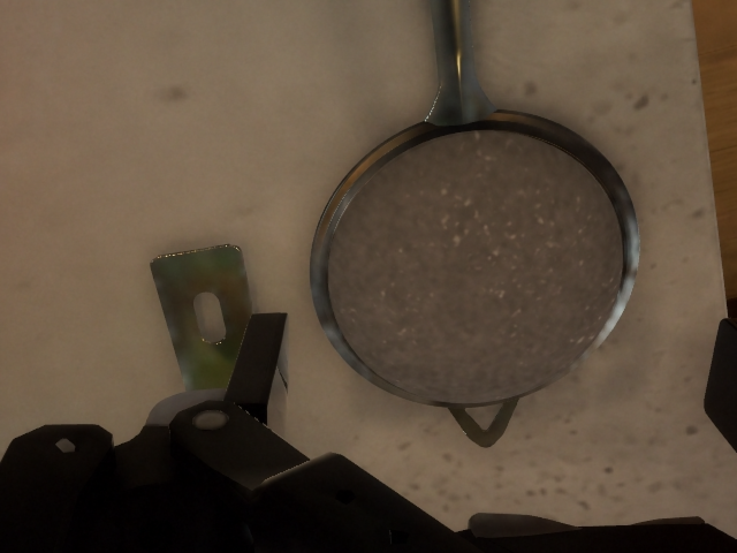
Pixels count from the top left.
The small metal strainer at (493, 311) and the spot at pixel (501, 406): which of them is farther from the lens? Answer in a sentence.
Answer:
The spot at pixel (501, 406) is the farther one.
How much farther than the spot at pixel (629, 30) is the spot at pixel (636, 360) from the camera? Tell me briefly.
Answer:
About 29 millimetres.
How far are the spot at pixel (569, 93) and the spot at pixel (268, 396) from each other? Tell me briefly.
Answer:
Roughly 99 millimetres in a straight line.
Looking at this photo, is the spot at pixel (268, 396) or the spot at pixel (569, 93) farther from where the picture was taken? Answer in a sentence.
Answer:
The spot at pixel (569, 93) is further away.
